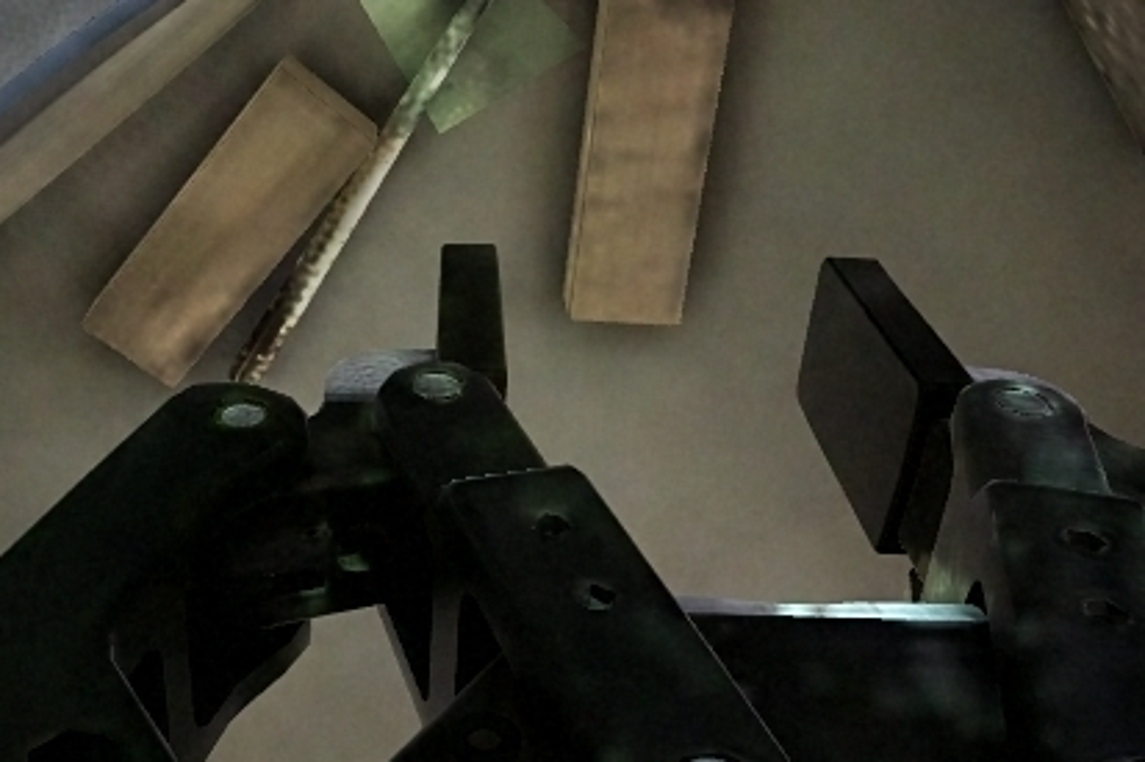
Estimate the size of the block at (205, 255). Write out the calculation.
Physical size ~ 7.7 cm
Endpoints: (125, 357), (337, 91)
Apparent size = sqrt((337 - 125)**2 + (357 - 91)**2) = 340 px
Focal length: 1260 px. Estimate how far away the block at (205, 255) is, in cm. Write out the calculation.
Distance from the camera = focal length * physical size / apparent size = 1260 * 7.7 / 340 = 28.5 cm
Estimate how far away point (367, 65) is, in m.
0.273
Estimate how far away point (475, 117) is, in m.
0.279
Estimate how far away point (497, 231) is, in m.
0.291
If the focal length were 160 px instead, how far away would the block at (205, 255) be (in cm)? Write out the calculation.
Distance from the camera = focal length * physical size / apparent size = 160 * 7.7 / 340 = 3.6 cm
